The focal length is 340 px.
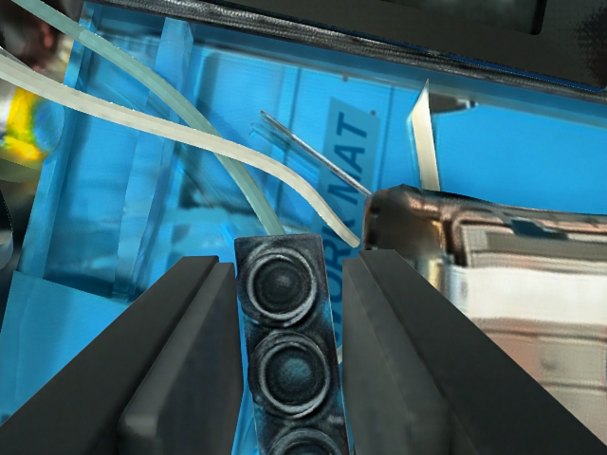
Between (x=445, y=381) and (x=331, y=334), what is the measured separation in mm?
39

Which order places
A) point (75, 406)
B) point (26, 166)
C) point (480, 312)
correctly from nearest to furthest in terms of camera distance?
point (75, 406)
point (480, 312)
point (26, 166)

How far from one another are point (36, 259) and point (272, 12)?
119 mm

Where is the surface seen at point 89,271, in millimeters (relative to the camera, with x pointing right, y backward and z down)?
(-79, -122, 16)

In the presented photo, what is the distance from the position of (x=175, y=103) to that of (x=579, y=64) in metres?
0.133

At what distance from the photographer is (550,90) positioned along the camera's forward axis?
120 millimetres

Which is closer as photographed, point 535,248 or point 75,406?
point 75,406

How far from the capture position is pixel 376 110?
0.429ft

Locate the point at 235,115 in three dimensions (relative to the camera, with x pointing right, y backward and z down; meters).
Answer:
(-0.026, -0.129, -0.043)

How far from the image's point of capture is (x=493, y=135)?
0.131m

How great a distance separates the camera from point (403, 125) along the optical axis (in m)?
0.131

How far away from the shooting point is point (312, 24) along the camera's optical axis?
115mm

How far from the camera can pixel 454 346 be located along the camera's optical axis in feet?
0.106

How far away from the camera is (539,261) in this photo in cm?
9.8

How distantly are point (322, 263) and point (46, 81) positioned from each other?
0.215 ft

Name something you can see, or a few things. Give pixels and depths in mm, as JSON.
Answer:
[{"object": "grey-green cable", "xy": [56, 18], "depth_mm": 107}, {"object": "thin metal screwdriver", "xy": [350, 180], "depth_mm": 125}]

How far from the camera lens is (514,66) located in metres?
0.115

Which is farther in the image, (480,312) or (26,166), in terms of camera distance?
(26,166)
